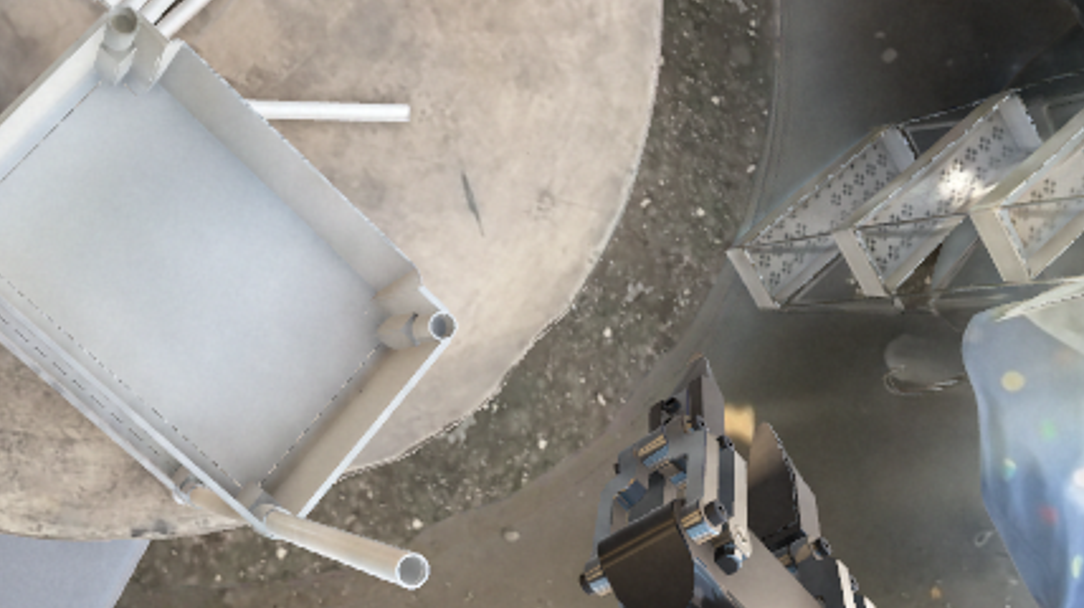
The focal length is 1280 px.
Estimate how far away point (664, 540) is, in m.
0.31
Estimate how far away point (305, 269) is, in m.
0.81
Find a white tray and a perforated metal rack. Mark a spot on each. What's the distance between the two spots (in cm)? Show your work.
White tray: pixel (226, 333), depth: about 79.2 cm
Perforated metal rack: pixel (902, 211), depth: about 179.3 cm
Difference across the image: about 81.3 cm
Depth difference = 179.3 - 79.2 = 100.1 cm
Total distance = sqrt(difference across the image^2 + depth difference^2) = sqrt(81.3^2 + 100.1^2) = 129.0 cm
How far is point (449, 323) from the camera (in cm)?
77.8
